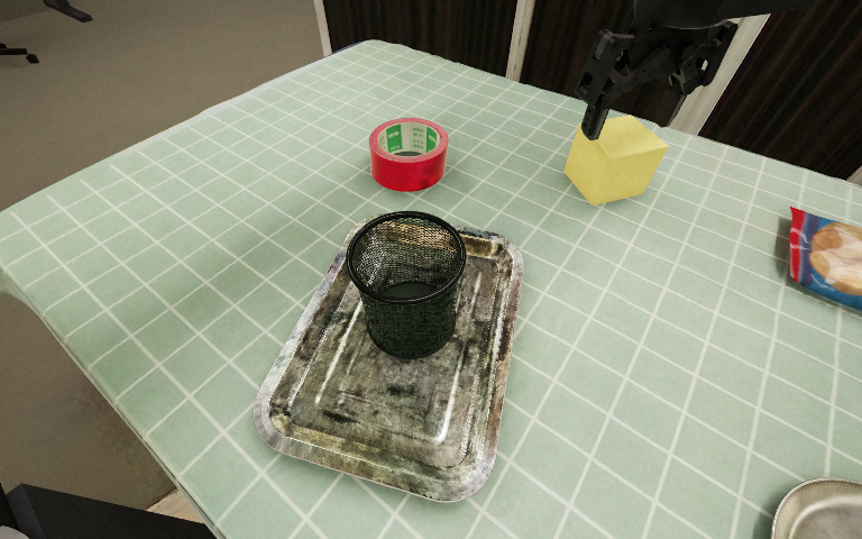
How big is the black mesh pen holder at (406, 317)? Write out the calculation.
Physical size: about 12.7 cm
Opposite edges: (406, 211), (406, 359)
Apparent size = 359 - 211 = 148 px
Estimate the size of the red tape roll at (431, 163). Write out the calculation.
Physical size: about 9.5 cm
Opposite edges: (369, 154), (446, 154)
Apparent size = 446 - 369 = 77 px
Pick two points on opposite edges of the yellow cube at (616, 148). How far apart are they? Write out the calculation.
Physical size: about 11.2 cm
Opposite edges: (587, 200), (634, 117)
Apparent size = sqrt((634 - 587)^2 + (200 - 117)^2) = 95 px
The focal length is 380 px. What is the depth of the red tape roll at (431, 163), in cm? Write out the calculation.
Distance = focal length * physical size / apparent size = 380 * 9.5 / 77 = 46.9 cm
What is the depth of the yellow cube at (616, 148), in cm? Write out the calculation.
Distance = focal length * physical size / apparent size = 380 * 11.2 / 95 = 44.8 cm
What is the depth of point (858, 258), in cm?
36.6
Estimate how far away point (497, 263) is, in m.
0.401
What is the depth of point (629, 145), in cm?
42.1
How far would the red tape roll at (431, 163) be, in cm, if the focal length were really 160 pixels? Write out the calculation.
Distance = focal length * physical size / apparent size = 160 * 9.5 / 77 = 19.7 cm
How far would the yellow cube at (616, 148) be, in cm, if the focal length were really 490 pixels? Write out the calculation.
Distance = focal length * physical size / apparent size = 490 * 11.2 / 95 = 57.8 cm
